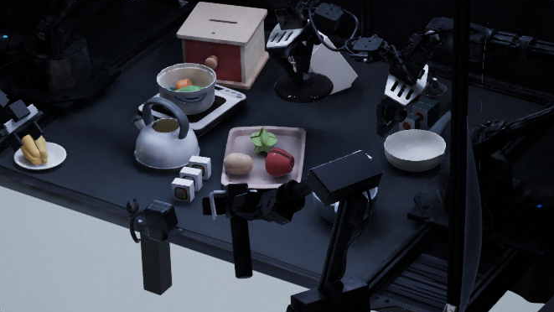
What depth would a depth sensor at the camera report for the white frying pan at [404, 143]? about 13.4 ft
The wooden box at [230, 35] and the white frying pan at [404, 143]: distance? about 1.4 ft
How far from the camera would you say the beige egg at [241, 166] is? about 13.1 ft
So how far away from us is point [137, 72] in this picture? about 14.4 ft
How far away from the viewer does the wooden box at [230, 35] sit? about 14.0 ft
